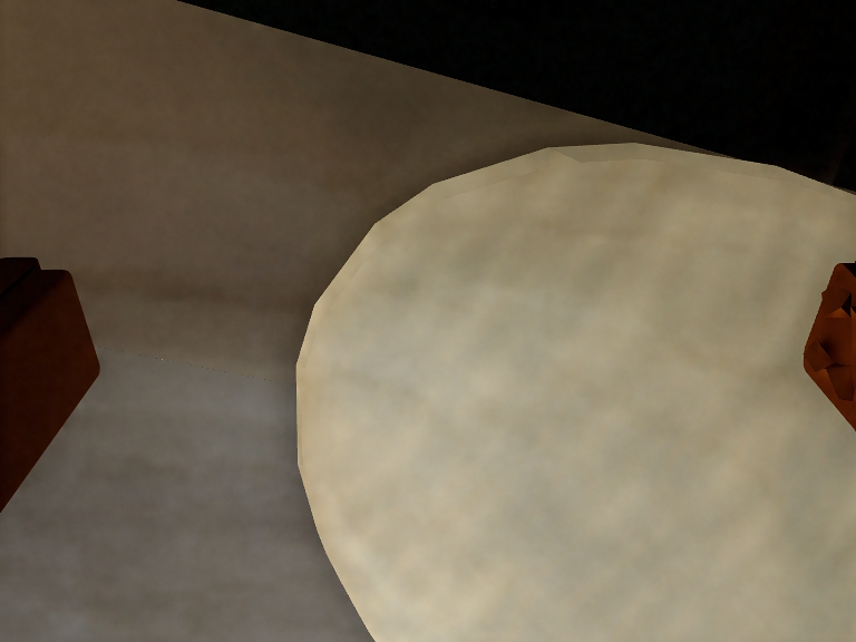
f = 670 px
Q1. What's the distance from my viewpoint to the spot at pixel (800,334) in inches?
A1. 3.2 inches

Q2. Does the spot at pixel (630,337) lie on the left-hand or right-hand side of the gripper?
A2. Right

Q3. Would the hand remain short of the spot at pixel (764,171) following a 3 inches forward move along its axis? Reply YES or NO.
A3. NO

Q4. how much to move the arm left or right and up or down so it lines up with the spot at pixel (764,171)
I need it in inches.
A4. Right by 1.7 inches and up by 0.2 inches

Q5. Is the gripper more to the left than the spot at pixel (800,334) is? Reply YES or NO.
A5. YES

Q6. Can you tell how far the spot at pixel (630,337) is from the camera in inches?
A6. 3.2 inches

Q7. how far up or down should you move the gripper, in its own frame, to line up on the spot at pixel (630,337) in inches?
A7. Down by 0.4 inches

